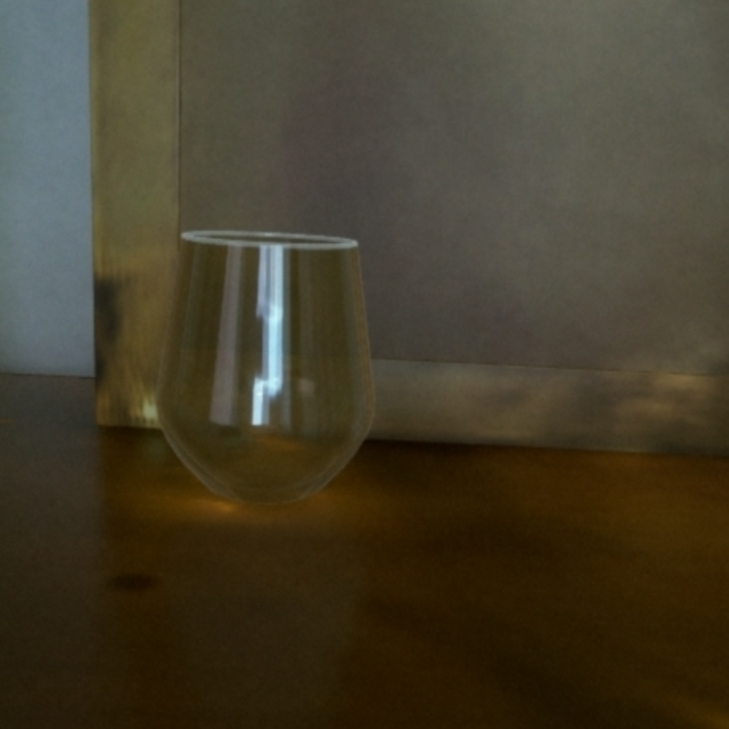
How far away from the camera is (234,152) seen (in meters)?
0.347

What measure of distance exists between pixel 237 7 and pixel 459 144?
0.125 metres

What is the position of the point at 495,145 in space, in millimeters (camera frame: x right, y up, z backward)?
(65, 109, -348)

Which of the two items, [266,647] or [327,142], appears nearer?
[266,647]

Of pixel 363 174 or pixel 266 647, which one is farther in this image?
pixel 363 174

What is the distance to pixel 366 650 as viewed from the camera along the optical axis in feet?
0.647

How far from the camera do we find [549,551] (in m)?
0.262

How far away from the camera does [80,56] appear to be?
460mm

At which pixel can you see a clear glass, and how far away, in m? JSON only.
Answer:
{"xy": [249, 414], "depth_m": 0.253}

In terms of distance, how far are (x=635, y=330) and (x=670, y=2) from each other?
158 mm

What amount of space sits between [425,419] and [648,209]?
0.155 metres

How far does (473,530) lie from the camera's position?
275mm

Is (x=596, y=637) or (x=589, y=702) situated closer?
(x=589, y=702)

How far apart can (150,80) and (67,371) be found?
250 mm

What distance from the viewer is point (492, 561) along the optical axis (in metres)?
0.252

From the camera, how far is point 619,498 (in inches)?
12.37

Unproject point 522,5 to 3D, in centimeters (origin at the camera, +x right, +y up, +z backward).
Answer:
(7.6, 17.2, -33.7)

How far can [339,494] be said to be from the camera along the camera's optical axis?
0.302m
